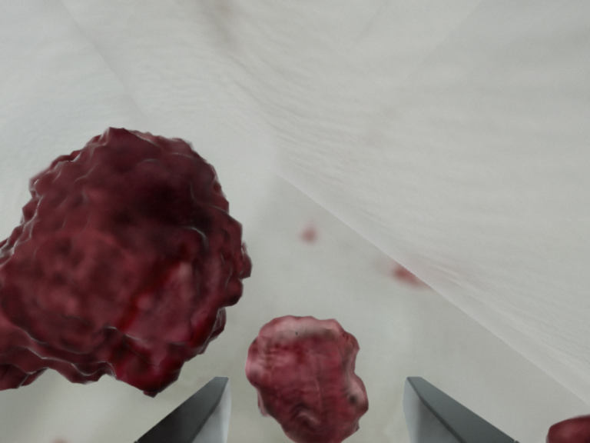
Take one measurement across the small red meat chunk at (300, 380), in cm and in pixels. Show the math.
Physical size ~ 2.8 cm
Endpoints: (255, 388), (354, 372)
Apparent size = sqrt((354 - 255)**2 + (388 - 372)**2) = 100 px
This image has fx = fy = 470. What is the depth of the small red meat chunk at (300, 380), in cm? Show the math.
Distance from the camera = focal length * physical size / apparent size = 470 * 2.8 / 100 = 13.2 cm
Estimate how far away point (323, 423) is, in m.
0.124
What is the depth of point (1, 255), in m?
0.113
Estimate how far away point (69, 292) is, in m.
0.103
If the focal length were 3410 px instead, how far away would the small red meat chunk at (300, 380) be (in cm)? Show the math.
Distance from the camera = focal length * physical size / apparent size = 3410 * 2.8 / 100 = 95.5 cm
